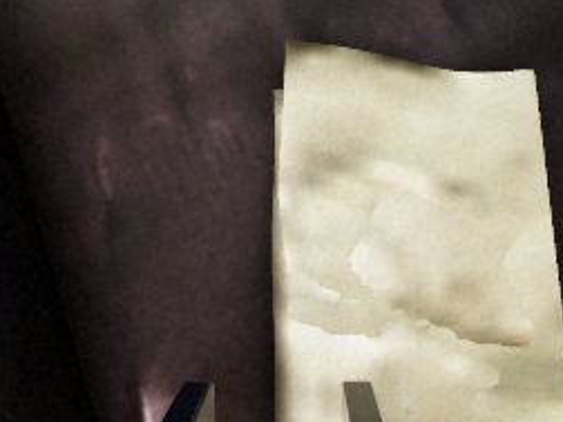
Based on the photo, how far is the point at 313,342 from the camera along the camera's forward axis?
128 millimetres

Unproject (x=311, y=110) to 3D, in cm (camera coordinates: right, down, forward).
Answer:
(1.2, -3.4, 12.5)

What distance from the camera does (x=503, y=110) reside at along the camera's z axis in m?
0.125

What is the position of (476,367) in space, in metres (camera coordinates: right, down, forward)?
(0.058, 0.041, 0.126)

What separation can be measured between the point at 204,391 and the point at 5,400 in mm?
43

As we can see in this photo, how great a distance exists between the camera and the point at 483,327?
0.412 feet

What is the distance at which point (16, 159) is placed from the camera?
0.136 meters

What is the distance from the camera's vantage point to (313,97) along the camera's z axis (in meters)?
0.125

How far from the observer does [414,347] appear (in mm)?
126

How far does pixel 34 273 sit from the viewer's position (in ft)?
0.421

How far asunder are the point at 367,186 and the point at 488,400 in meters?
0.067

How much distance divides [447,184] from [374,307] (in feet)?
0.141

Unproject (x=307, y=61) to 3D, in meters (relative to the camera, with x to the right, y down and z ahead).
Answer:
(0.010, -0.050, 0.124)

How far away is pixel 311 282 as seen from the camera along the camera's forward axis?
0.128 metres

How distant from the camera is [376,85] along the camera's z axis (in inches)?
4.88
